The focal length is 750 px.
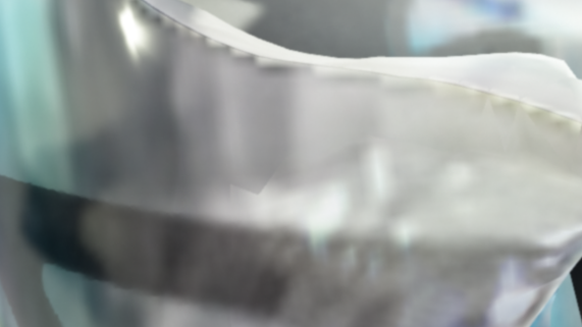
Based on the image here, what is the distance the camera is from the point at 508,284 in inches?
3.59

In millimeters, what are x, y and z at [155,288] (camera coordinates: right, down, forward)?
(-17, 16, 93)

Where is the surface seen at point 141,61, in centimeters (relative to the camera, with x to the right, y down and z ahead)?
(-1.7, -1.2, 8.6)

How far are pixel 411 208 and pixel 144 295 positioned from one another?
0.04m

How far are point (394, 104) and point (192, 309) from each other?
0.117 feet

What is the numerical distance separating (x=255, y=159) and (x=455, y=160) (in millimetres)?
22

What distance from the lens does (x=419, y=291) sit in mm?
90

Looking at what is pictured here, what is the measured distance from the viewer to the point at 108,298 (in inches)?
3.78

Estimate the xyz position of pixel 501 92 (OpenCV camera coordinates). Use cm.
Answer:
(2.2, -0.7, 7.7)

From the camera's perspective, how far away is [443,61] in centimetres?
9.3

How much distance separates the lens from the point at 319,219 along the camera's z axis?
8.6 centimetres

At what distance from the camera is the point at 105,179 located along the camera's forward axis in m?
0.09

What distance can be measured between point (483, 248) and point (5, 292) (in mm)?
69

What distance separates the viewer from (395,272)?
89 mm

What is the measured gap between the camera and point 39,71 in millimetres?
93

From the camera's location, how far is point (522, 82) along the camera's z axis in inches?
3.29

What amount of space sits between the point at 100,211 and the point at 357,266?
3.3cm
